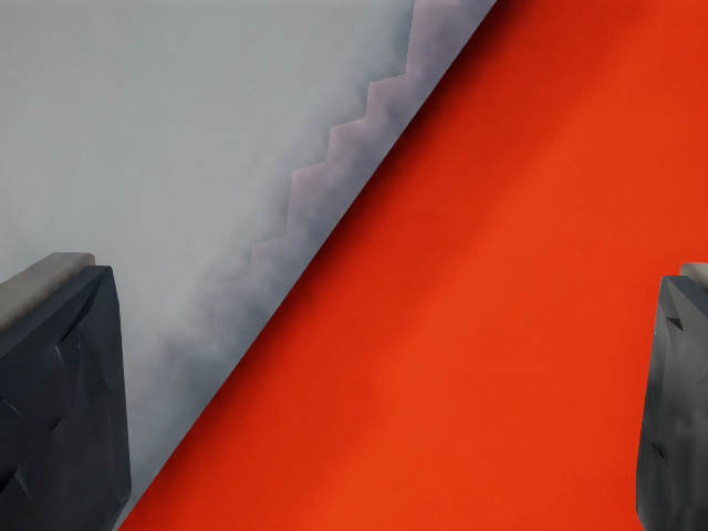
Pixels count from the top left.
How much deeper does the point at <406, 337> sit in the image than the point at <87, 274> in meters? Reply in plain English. The point at <406, 337> sits 0.068 meters further back.
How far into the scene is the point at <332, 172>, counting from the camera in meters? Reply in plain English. 0.128 meters, roughly.
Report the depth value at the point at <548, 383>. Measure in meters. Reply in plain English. Approximately 0.131 meters.
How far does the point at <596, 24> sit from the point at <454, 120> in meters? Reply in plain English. I'd say 0.026 meters.
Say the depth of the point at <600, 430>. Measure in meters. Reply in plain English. About 0.128 meters.
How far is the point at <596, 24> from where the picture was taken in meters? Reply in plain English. Maybe 0.130 meters.
